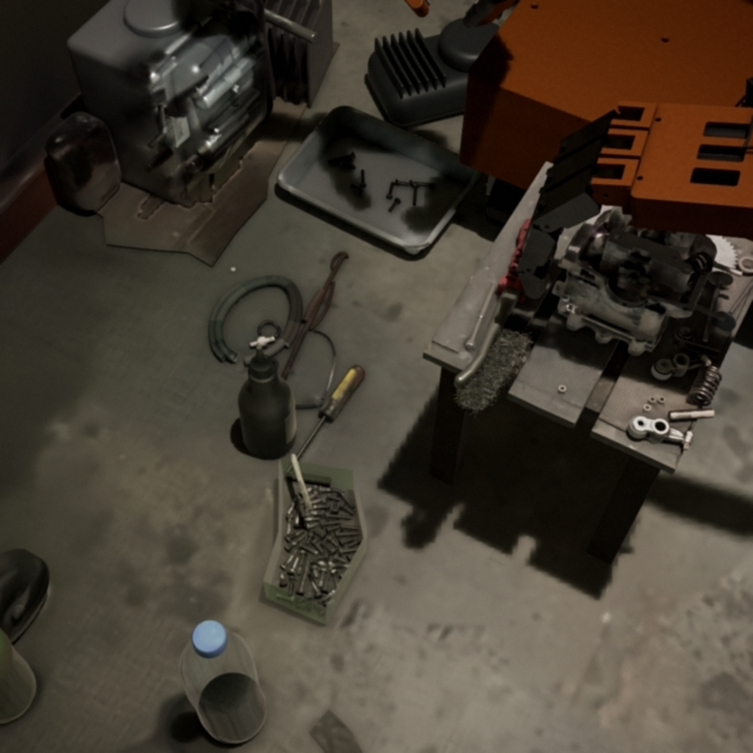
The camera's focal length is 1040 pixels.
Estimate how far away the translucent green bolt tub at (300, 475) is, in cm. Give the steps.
Physical span ~ 18.8 cm
Opposite edges: (308, 617), (327, 465)
Span in the image = sqrt((327 - 308)**2 + (617 - 465)**2) = 153 px
Depth = focal length * physical span / span in the image = 1040 * 18.8 / 153 = 127.8 cm
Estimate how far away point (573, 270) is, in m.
1.033
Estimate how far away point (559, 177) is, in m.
0.919
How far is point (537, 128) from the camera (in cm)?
132.1
